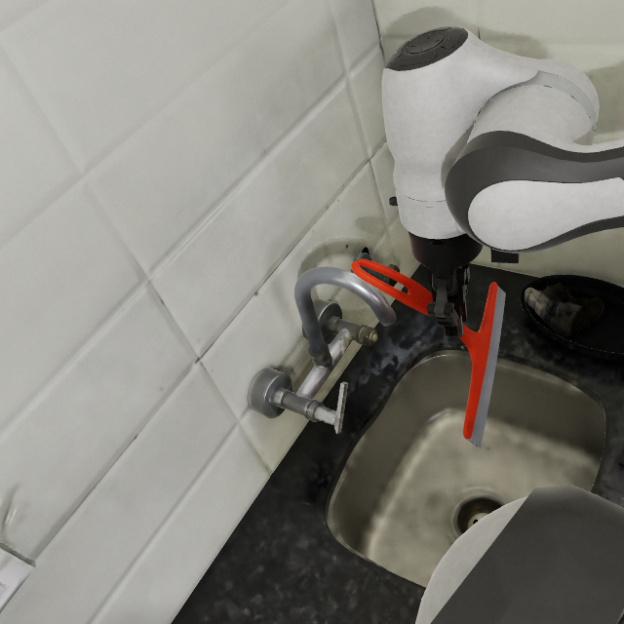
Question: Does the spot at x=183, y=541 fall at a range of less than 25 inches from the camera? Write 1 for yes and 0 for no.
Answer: 0

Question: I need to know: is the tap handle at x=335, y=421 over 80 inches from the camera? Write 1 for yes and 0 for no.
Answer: 0

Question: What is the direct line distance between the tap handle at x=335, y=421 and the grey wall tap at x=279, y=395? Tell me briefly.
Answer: Somewhere around 3.9 inches.

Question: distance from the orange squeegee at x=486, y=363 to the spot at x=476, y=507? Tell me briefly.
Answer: Roughly 20.2 inches.

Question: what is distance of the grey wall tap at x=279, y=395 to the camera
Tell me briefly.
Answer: Roughly 38.2 inches from the viewpoint.

